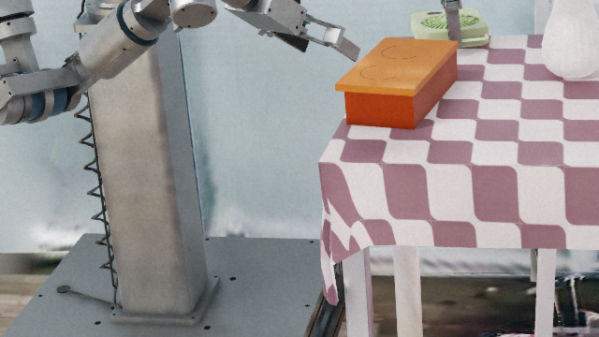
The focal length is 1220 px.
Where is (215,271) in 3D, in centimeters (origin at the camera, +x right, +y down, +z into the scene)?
(-17.1, 21.1, 250.0)

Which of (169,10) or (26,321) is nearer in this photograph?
(169,10)

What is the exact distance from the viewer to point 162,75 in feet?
7.069

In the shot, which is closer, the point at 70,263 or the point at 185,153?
the point at 185,153

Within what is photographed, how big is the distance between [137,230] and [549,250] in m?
0.845

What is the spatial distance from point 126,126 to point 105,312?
1.354 ft

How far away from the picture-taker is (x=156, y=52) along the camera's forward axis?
2.127 m

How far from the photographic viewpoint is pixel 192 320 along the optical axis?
2.309 m

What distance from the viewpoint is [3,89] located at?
1.652 m

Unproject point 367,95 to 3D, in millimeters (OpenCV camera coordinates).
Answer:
(110, -117, 1978)

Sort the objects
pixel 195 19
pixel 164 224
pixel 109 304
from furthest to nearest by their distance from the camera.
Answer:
pixel 109 304 > pixel 164 224 > pixel 195 19

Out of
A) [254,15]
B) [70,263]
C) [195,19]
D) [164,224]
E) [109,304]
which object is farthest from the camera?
[70,263]

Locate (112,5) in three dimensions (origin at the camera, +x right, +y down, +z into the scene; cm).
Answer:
(-32.2, -28.2, 211.4)

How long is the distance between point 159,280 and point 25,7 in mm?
750

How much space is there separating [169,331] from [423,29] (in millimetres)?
744

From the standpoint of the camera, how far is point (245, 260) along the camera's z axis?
99.77 inches

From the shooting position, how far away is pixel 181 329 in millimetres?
2301

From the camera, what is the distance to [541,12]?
265.9 cm

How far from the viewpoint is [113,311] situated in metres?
2.362

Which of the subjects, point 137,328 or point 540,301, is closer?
point 137,328

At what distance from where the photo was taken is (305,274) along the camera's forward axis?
245.8 cm

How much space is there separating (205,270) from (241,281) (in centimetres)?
8.2

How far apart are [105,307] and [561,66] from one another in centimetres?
98.9
